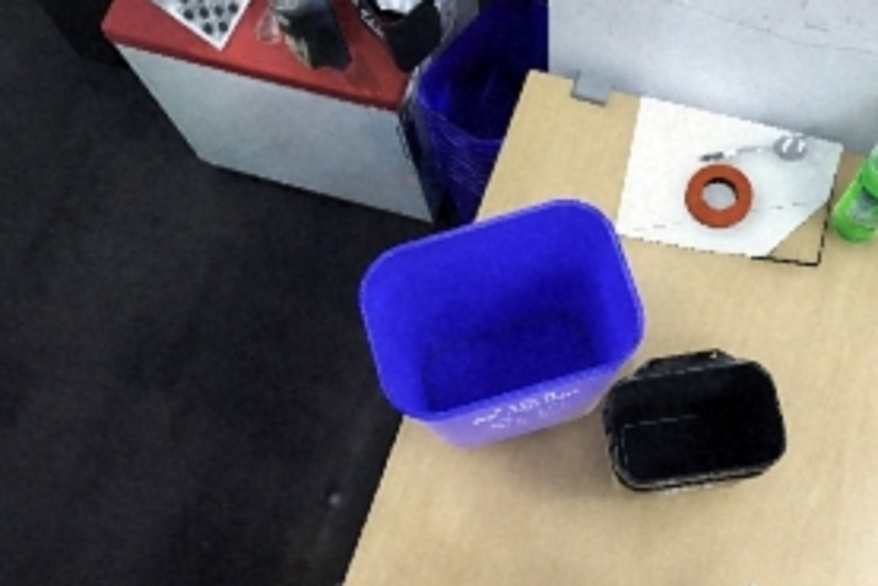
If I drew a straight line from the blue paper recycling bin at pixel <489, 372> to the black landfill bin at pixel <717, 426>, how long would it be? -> The real-world distance between the blue paper recycling bin at pixel <489, 372> and the black landfill bin at pixel <717, 426> is approximately 31 cm.
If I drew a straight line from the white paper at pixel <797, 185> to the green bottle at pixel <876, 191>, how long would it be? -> The real-world distance between the white paper at pixel <797, 185> and the green bottle at pixel <876, 191> is approximately 18 cm.
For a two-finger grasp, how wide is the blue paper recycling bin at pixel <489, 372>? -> Measured across, the blue paper recycling bin at pixel <489, 372> comes to 29 cm.
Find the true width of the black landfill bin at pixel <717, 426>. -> From the image, the width of the black landfill bin at pixel <717, 426> is estimated at 20 cm.
